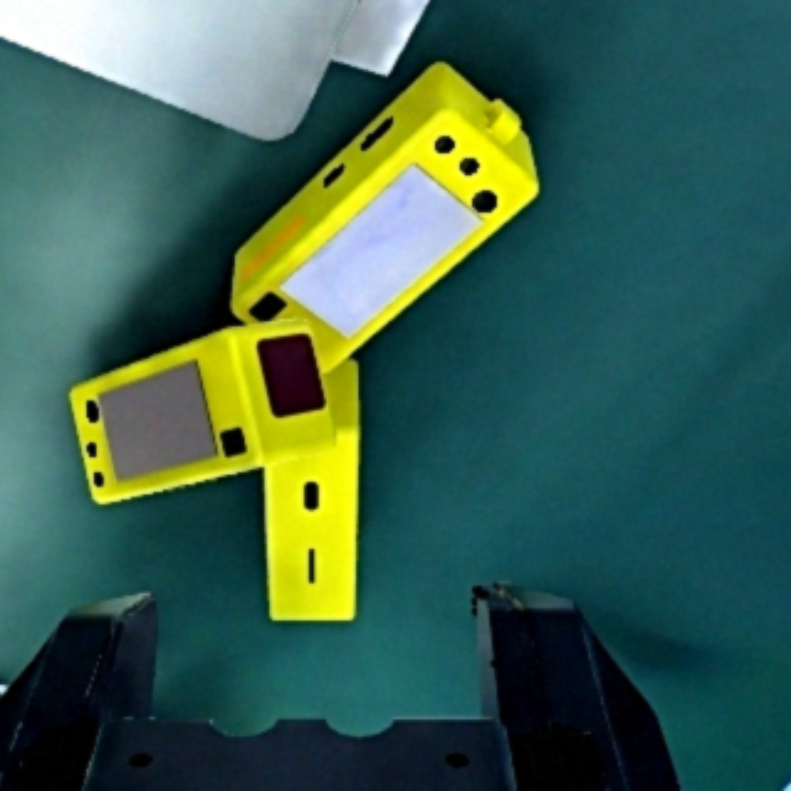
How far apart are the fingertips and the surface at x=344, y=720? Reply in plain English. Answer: roughly 19.3cm
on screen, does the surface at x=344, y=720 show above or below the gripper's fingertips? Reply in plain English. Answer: In the photo, the surface at x=344, y=720 is below the gripper's fingertips.
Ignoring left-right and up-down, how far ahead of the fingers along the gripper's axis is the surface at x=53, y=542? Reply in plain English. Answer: That'd be 12.5cm.
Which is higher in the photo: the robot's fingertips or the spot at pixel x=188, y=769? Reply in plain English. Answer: The robot's fingertips are higher in the photo.
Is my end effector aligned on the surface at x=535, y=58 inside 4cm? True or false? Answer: False.
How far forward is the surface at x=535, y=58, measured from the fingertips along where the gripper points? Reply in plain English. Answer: Still 8.1cm.
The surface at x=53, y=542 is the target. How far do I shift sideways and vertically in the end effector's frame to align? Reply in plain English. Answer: It's 7.0cm to the left and 5.2cm down in the gripper's frame.
